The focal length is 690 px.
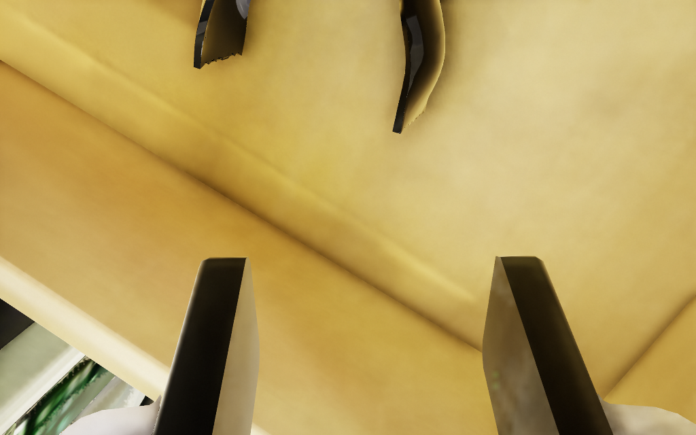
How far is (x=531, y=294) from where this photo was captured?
0.298 ft

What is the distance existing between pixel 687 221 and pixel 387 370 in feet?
0.326

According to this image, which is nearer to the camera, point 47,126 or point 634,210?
point 634,210

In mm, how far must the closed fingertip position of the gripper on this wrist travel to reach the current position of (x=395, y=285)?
139

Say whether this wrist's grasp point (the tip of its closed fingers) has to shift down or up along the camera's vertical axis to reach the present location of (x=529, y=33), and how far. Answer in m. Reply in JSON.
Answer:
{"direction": "up", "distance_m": 0.065}

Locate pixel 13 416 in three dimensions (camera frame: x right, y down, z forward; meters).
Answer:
(-0.165, 0.098, 0.339)

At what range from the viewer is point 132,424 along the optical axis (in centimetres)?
7.6

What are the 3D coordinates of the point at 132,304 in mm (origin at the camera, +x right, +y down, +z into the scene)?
(-61, 25, 194)

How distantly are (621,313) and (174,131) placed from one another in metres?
0.167

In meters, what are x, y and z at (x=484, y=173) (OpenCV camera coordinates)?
(0.043, -0.014, 0.217)

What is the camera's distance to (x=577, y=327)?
22.5 cm

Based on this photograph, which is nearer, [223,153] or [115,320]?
[115,320]

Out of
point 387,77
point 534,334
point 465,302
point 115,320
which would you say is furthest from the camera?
point 465,302

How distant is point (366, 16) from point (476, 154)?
2.15 inches

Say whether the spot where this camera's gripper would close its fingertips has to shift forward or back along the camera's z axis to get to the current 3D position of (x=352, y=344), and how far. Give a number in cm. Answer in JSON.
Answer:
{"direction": "forward", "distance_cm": 11.2}

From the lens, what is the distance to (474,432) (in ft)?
0.682

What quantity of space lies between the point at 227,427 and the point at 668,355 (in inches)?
6.41

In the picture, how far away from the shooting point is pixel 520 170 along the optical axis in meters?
0.212

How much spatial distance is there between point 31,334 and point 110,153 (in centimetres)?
16.2

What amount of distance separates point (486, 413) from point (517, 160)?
0.262ft

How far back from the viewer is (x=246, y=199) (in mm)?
254

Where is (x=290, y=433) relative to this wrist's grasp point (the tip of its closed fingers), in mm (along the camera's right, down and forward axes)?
(-18, 44, 74)

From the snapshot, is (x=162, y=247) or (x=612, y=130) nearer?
(x=612, y=130)

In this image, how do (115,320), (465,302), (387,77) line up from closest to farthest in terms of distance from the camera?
(115,320) → (387,77) → (465,302)

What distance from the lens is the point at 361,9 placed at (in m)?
0.211

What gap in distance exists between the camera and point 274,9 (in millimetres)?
221

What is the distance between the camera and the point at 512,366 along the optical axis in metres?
0.090
